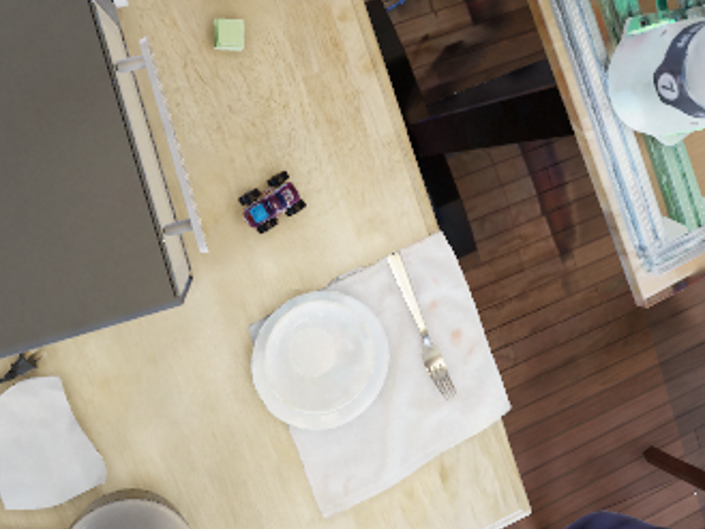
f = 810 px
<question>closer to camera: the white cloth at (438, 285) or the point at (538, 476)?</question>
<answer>Of the point at (538, 476) and the white cloth at (438, 285), the one nearer the lens is the white cloth at (438, 285).</answer>
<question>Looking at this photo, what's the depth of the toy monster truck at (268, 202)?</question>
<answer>In this image, the depth of the toy monster truck at (268, 202) is roughly 0.94m.</answer>
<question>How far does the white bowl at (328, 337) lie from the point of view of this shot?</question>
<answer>Along the camera's viewing axis, the white bowl at (328, 337) is 1.01m out.</answer>
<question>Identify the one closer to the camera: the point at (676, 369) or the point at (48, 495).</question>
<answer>Between the point at (48, 495) and the point at (676, 369), the nearer to the camera turns out to be the point at (48, 495).</answer>
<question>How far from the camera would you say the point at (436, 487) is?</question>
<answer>The depth of the point at (436, 487) is 1.08m.</answer>
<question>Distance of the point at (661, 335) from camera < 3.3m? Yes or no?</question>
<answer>Yes.</answer>
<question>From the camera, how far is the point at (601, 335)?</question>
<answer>The point at (601, 335) sits 2.17m from the camera.</answer>
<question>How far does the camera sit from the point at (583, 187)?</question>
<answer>The camera's distance to the point at (583, 187) comes out to 2.12m.</answer>
